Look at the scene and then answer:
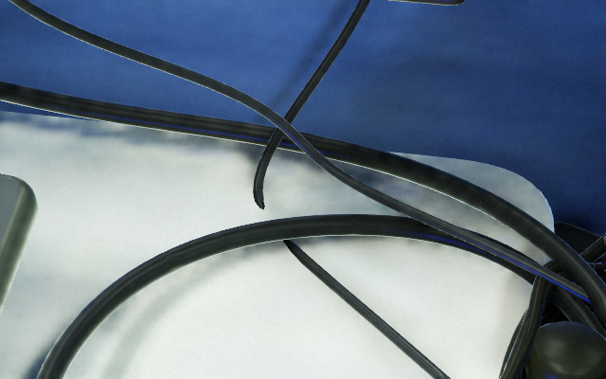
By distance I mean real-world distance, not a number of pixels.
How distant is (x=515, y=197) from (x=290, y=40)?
93 millimetres

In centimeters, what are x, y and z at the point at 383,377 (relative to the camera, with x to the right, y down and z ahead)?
(2.2, 5.1, 41.7)

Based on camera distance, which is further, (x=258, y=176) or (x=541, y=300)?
(x=258, y=176)

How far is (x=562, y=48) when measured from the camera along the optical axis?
19.25 inches

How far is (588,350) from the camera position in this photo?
40.9 centimetres

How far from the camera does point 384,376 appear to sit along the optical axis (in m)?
0.417

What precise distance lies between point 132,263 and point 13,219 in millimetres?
72

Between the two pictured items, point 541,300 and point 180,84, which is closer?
point 541,300

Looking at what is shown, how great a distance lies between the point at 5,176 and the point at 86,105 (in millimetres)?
104

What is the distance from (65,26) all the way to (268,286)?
94 millimetres

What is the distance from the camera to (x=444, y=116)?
0.515 m

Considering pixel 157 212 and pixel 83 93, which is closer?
pixel 157 212

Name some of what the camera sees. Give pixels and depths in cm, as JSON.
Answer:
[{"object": "thin black cable", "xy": [322, 272], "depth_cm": 44.7}, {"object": "thick cable", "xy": [384, 159], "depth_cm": 47.4}]

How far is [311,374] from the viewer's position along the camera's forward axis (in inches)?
16.49

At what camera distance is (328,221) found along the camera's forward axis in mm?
456

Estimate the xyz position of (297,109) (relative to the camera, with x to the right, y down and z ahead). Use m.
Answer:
(-0.002, -0.025, 0.480)

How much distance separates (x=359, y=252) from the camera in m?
0.459

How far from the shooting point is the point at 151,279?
16.92 inches
